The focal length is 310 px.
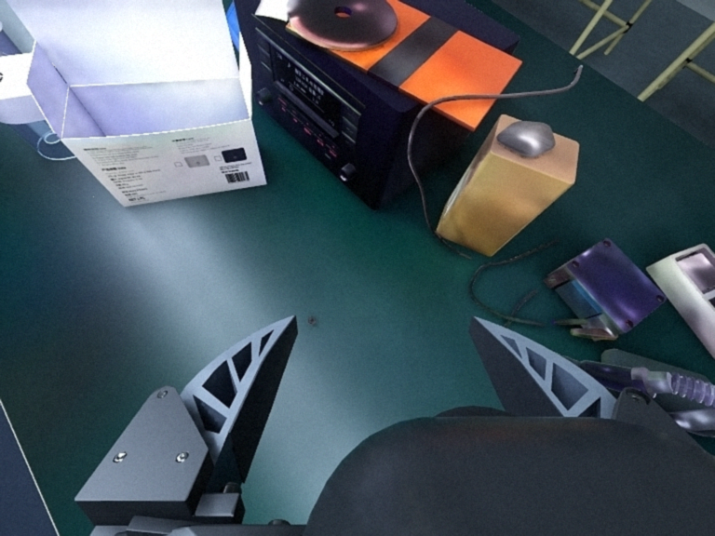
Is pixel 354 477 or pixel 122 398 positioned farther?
pixel 122 398

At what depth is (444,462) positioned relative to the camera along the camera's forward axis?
0.019 meters

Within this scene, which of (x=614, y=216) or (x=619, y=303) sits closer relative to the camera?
(x=619, y=303)

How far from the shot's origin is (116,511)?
0.228ft

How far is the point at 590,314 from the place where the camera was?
0.356 meters

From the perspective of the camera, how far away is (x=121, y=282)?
33.5 centimetres

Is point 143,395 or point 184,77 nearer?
point 143,395

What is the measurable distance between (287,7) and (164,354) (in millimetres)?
363

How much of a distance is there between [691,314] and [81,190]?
0.771 m

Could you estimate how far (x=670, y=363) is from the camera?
1.204ft

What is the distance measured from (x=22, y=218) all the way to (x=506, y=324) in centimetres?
57.4

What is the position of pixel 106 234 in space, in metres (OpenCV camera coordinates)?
(-0.291, -0.039, 0.356)

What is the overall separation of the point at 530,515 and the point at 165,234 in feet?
1.391

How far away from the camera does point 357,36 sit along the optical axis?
0.291 m

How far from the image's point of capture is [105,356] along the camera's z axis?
303 mm

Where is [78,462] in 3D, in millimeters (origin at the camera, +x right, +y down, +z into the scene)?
(-243, 169, 267)

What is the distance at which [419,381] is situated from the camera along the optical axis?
32.7 cm
